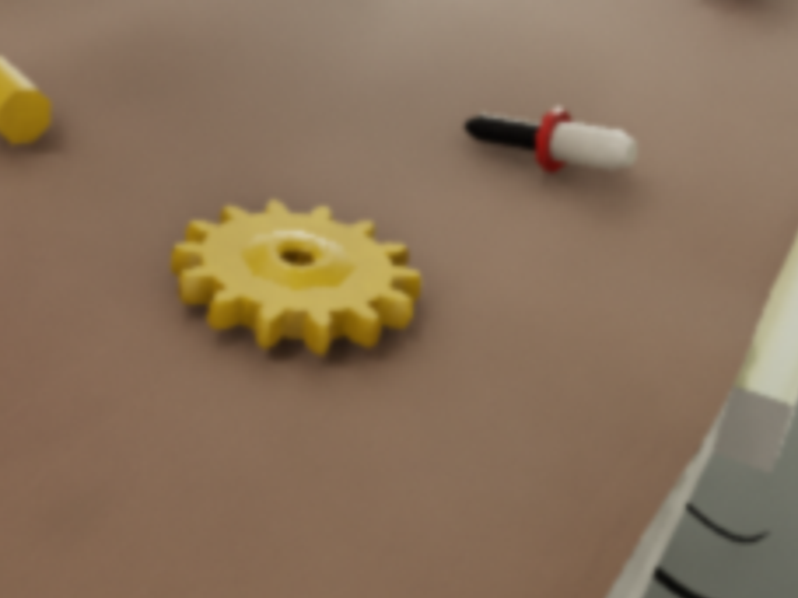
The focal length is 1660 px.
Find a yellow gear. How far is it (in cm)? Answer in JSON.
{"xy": [313, 281], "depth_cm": 50.0}
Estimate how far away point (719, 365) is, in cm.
50.3
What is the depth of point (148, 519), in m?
0.418
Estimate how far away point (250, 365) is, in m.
0.482
